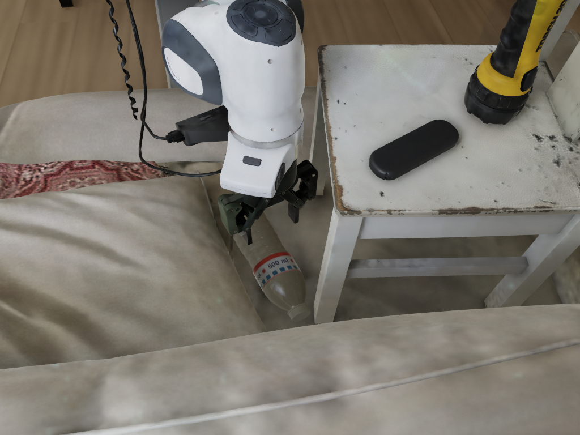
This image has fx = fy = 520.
- Compute the depth of the water bottle at (271, 276) in camera coordinates.
- Around 74.2 centimeters
- What distance separates the torch at (498, 103) from the dark grey remote at (395, 154)?
- Around 13.1 centimeters
- Please report the distance between the lens and the dark grey remote at (395, 154).
- Around 55.5 centimeters
